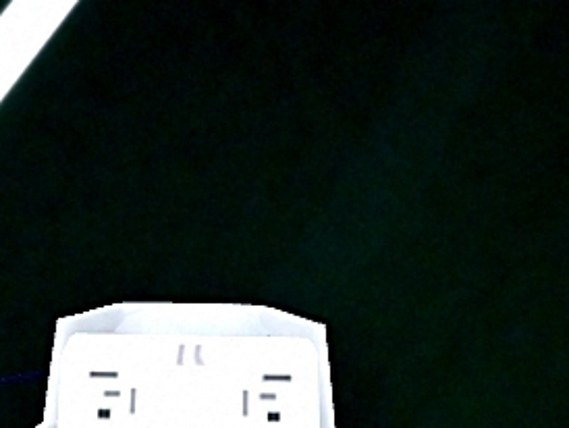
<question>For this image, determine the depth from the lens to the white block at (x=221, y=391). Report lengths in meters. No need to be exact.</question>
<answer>About 0.09 m.</answer>
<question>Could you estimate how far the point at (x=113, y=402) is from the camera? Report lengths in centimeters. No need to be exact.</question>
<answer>About 9 cm.</answer>
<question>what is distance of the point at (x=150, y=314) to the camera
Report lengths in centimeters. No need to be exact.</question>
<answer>About 10 cm.</answer>
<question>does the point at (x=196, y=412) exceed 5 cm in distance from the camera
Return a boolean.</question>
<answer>True</answer>
